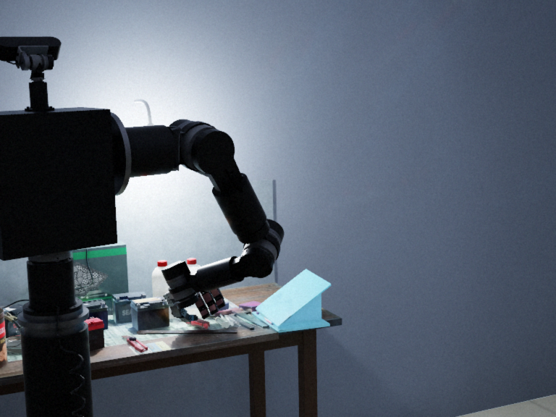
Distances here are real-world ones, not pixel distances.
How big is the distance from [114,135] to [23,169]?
26.5 centimetres

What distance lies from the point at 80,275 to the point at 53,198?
3.285 feet

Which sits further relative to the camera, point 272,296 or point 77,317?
point 272,296

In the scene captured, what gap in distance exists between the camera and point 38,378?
2173 millimetres

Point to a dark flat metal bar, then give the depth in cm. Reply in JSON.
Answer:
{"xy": [142, 332], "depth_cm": 289.4}

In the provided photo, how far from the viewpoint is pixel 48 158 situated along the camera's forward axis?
207.9 cm

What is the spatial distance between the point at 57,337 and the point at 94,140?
49.6 cm

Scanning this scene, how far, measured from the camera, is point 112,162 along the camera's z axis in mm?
2179

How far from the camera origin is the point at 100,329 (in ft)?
9.01

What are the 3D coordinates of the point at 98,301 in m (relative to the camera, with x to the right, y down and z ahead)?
(-0.609, 0.316, 2.970)

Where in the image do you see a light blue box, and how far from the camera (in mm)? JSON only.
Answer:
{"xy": [305, 300], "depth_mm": 2920}

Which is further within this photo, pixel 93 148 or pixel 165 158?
pixel 165 158

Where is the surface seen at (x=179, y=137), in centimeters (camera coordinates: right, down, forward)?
(-26.6, -19.1, 236.5)

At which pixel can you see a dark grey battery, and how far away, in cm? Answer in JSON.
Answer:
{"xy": [148, 315], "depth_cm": 293.5}

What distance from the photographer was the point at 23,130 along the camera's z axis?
80.05 inches

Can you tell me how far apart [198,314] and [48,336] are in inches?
37.63

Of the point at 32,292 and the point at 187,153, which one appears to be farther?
the point at 187,153

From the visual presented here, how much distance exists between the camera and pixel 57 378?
217.1 centimetres

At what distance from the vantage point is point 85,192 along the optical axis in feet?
7.04

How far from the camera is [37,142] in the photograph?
205.7cm
